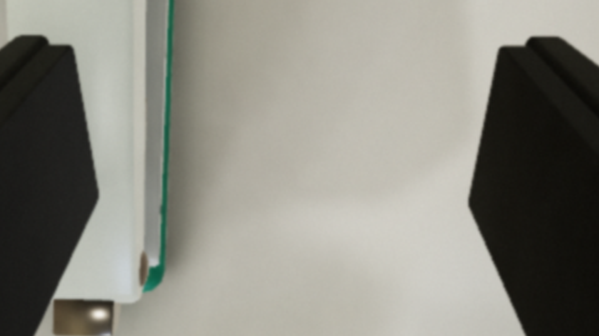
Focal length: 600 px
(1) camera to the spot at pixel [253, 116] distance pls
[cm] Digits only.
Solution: 13.7
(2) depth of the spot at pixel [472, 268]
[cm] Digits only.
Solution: 14.6
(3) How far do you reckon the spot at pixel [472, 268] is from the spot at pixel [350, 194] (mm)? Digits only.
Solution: 34
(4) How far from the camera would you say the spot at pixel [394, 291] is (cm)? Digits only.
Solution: 14.4
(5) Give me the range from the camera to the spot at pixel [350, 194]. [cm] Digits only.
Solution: 14.1
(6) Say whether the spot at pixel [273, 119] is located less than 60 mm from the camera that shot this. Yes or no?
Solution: no
